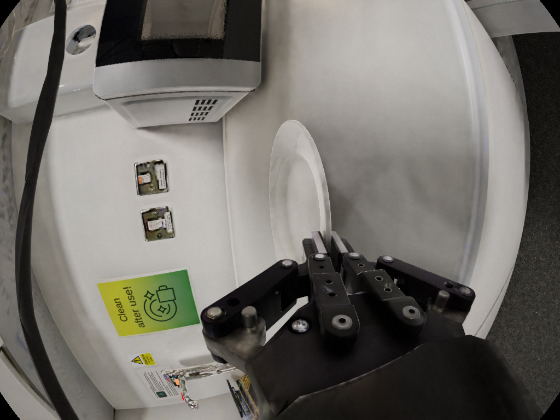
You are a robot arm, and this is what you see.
farther item, pixel <198, 416> vs pixel <36, 299> - pixel <198, 416>
spatial distance pixel <362, 237> to pixel <198, 416> - 96.9 cm
3D dist pixel <36, 299> to pixel <248, 242> - 67.5 cm
range to pixel <135, 353> - 55.5 cm
distance camera to pixel <318, 216> - 19.7 cm
far object pixel <362, 237> vs pixel <299, 115> - pixel <299, 115>
